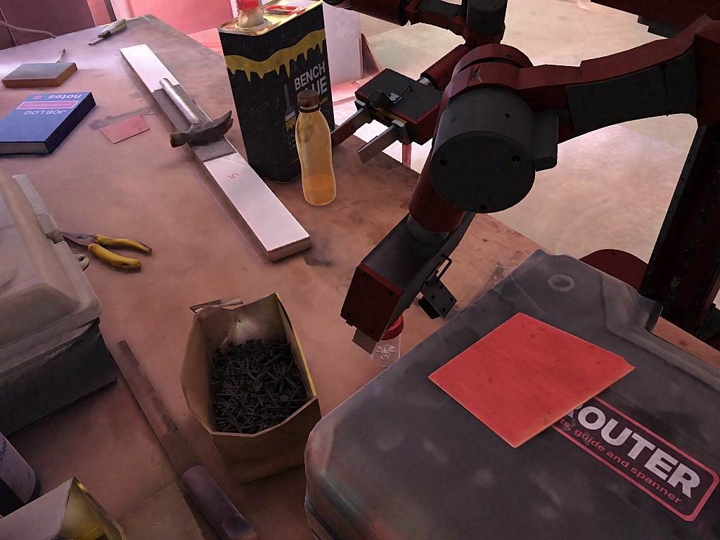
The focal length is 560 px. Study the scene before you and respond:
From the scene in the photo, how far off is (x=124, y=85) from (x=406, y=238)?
43.34 inches

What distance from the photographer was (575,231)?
2.112 meters

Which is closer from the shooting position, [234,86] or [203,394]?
[203,394]

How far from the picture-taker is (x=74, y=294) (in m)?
0.575

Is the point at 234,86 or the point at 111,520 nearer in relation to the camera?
the point at 111,520

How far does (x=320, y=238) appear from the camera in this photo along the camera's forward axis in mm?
818

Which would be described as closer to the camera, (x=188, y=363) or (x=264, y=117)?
(x=188, y=363)

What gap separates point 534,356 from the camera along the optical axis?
1.336 ft

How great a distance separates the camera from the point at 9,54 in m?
1.527

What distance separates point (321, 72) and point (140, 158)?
1.247 ft

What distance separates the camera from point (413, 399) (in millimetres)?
389

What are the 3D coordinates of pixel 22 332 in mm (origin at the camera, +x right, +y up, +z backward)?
(-325, -61, -538)

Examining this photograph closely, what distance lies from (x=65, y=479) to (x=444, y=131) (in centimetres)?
49.9

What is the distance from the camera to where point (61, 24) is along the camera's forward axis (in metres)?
1.623

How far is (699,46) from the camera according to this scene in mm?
283

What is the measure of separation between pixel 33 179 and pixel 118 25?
817 mm

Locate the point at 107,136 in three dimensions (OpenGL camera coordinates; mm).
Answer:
(-502, 266, -1109)

